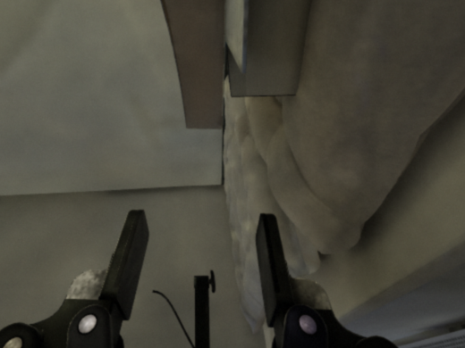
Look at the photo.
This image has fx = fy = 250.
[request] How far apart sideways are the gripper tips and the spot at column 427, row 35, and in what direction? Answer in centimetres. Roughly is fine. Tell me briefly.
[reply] That's 7 cm right.
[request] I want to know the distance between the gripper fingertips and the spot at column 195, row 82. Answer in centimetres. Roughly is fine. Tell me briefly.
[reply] Looks like 7 cm.
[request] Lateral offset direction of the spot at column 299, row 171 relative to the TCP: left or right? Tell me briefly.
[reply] The spot at column 299, row 171? right.
